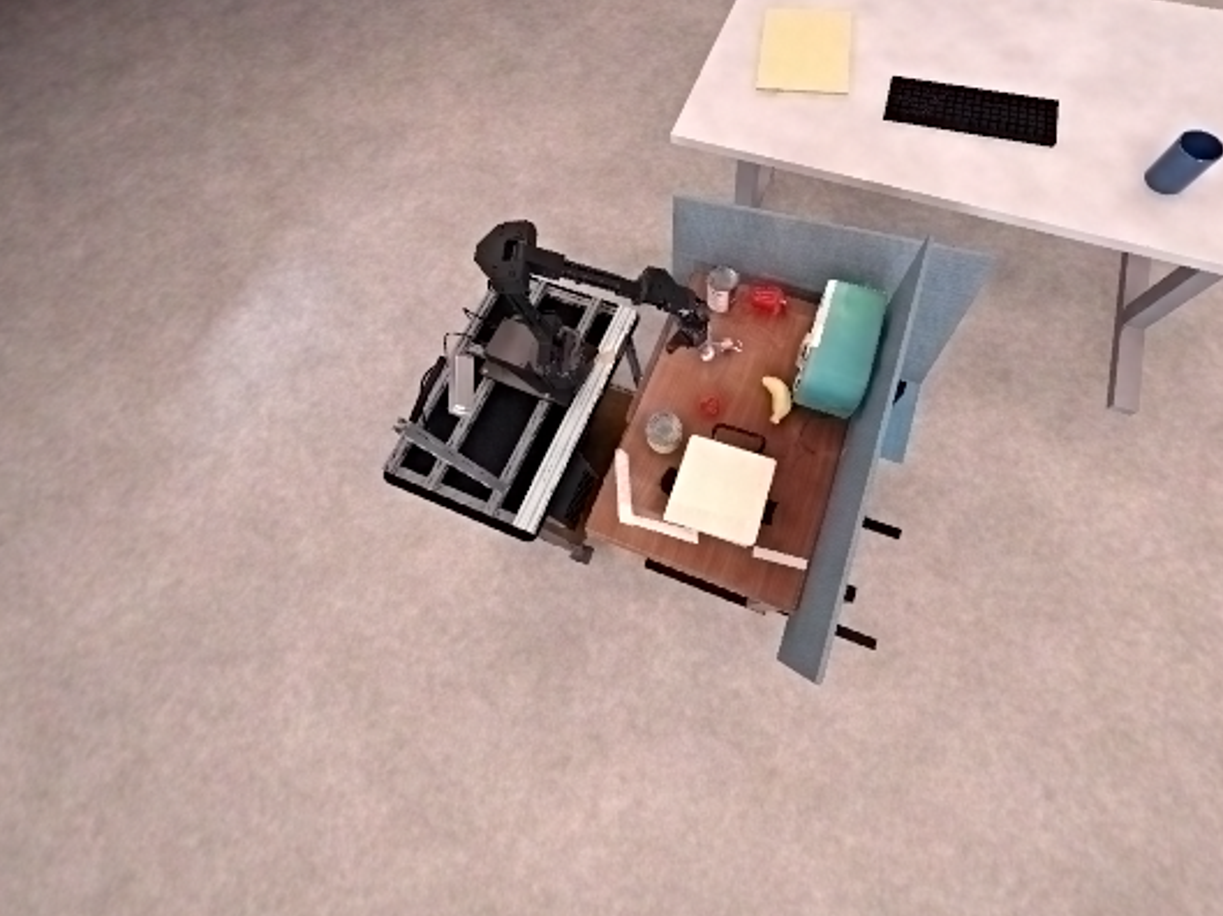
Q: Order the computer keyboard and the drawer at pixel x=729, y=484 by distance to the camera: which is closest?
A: the drawer
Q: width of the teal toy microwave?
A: 12.1 centimeters
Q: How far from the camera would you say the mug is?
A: 107.1 centimeters
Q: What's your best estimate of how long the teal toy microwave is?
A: 23.1 centimeters
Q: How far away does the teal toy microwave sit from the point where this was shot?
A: 95.2 centimeters
